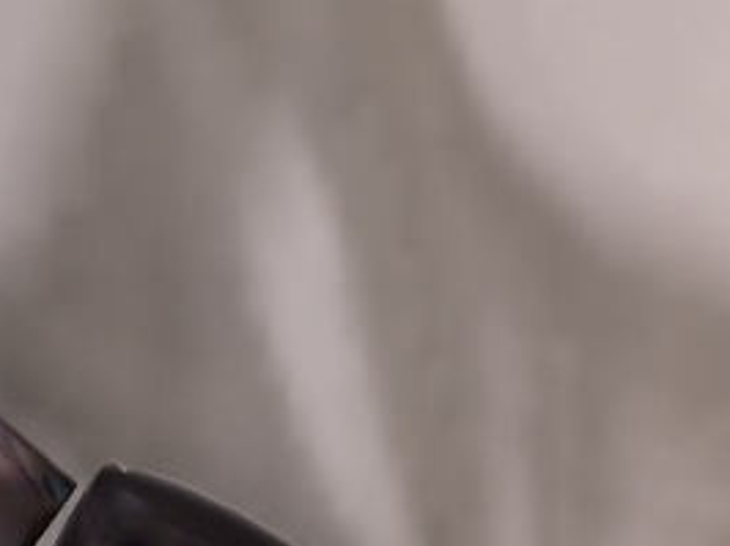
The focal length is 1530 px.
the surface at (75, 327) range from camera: 107 millimetres
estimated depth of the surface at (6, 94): 101 millimetres
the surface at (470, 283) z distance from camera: 104 millimetres
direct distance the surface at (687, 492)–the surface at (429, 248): 27 millimetres
